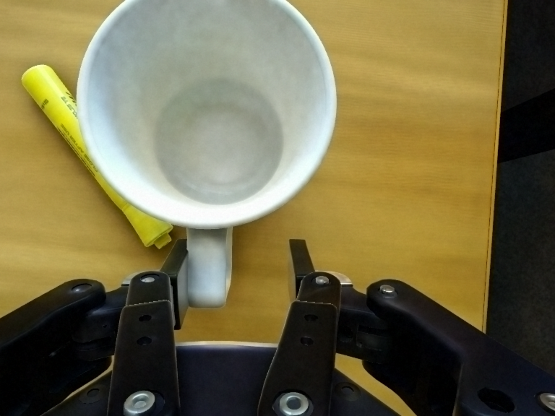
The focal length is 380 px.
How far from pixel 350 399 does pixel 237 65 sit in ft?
0.547

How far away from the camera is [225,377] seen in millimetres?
79

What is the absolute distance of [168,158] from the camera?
215 mm

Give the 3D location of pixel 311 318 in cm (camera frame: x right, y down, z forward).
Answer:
(0.8, 2.6, 9.2)

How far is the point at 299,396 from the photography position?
6.7 centimetres

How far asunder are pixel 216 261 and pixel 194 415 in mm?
79

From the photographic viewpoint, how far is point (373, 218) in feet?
0.772

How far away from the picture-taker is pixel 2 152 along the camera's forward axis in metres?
0.217

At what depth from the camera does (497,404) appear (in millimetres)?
76

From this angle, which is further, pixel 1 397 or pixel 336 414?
pixel 1 397

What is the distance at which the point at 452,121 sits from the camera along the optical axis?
0.243m

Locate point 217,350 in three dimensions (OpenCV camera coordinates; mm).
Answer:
(-14, 33, 87)

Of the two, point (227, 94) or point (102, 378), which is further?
point (227, 94)

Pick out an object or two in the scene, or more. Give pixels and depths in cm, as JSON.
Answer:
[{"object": "white cup", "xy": [259, 115], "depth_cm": 22.3}]

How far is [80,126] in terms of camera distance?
0.442 ft

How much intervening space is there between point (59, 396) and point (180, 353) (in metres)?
0.044

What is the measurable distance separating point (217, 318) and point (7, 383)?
0.443 ft

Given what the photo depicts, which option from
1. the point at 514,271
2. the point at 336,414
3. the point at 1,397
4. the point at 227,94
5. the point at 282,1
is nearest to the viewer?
the point at 336,414
